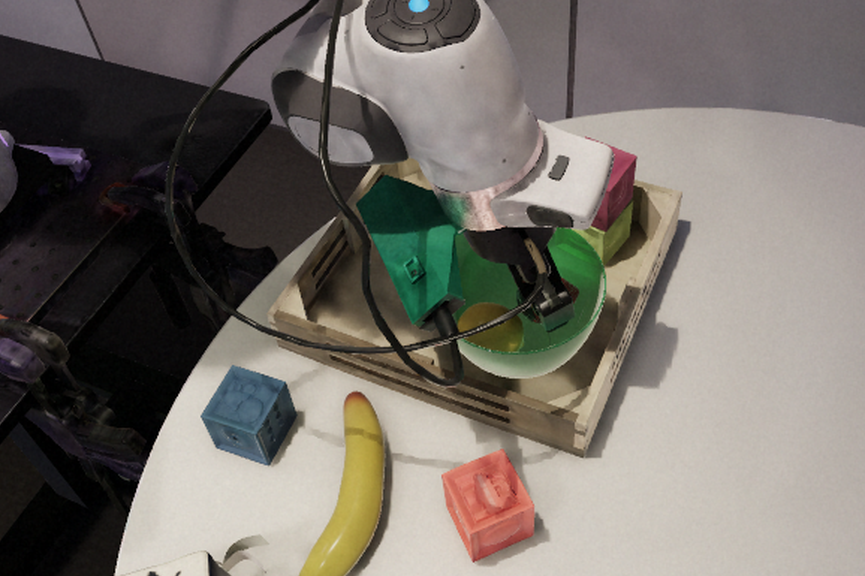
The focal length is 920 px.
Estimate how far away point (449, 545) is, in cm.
72.7
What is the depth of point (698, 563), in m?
0.700
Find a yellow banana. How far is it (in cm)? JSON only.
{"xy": [321, 573], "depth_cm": 69.4}
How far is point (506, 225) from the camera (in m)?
0.653
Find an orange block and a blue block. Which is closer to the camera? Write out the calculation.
Orange block: pixel (499, 512), depth ~ 68.6 cm
Blue block: pixel (238, 422), depth ~ 75.9 cm
Depths: 68.6 < 75.9
Answer: orange block
